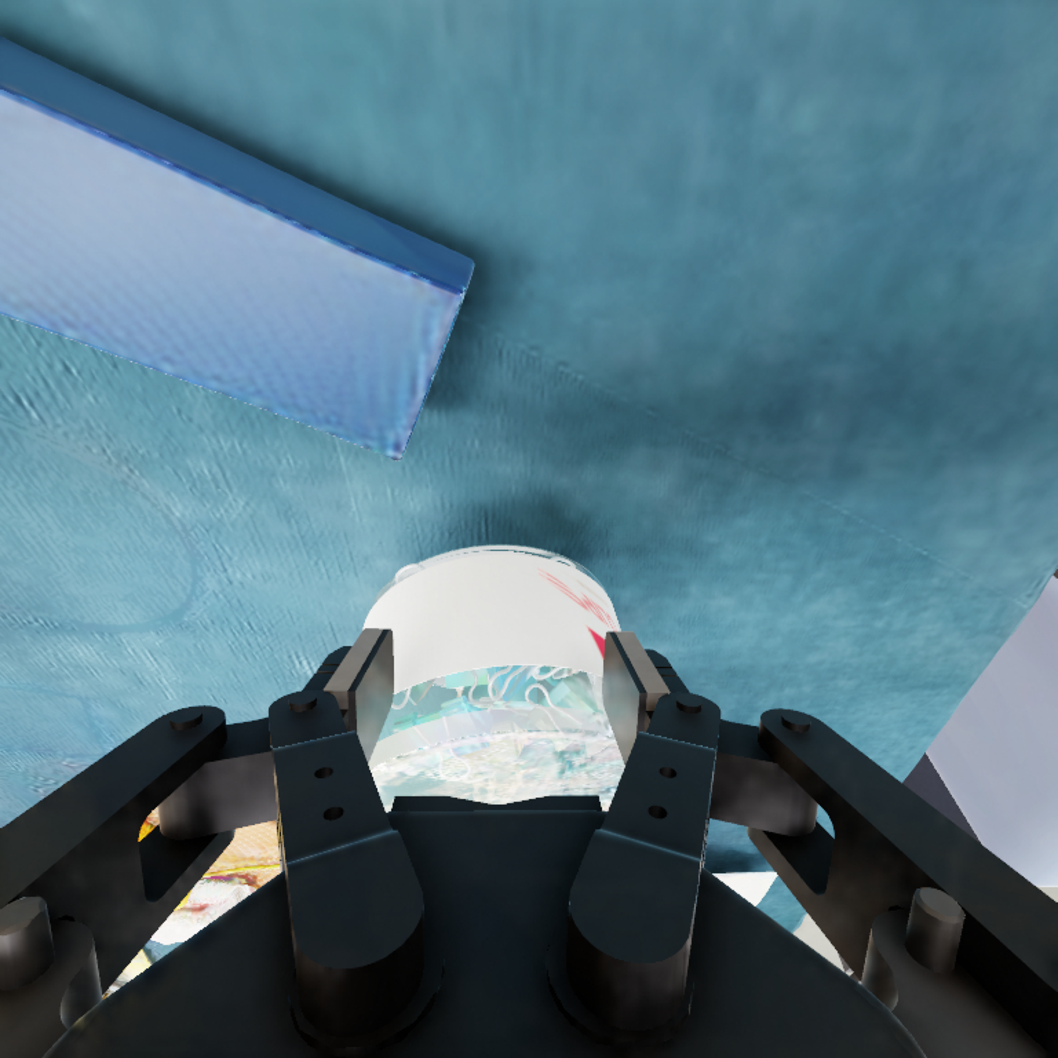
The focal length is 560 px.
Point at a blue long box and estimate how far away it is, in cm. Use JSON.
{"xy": [263, 259], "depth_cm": 13.3}
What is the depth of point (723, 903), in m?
0.067
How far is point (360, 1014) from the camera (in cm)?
5.0
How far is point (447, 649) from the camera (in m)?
0.158
